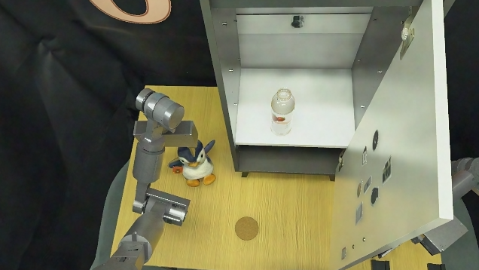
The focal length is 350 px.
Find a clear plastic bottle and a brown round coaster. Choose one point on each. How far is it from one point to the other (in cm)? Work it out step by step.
Clear plastic bottle: pixel (286, 113), depth ≈ 97.8 cm
Brown round coaster: pixel (247, 230), depth ≈ 133.7 cm
Offset in the image plane ≈ 39.6 cm
Depth offset = 133.7 − 97.8 = 35.9 cm
Total distance = √(offset in the image plane² + depth offset²) = √(39.6² + 35.9²) = 53.5 cm
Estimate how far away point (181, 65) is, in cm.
154.9
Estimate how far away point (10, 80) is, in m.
1.316
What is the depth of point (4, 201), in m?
1.330
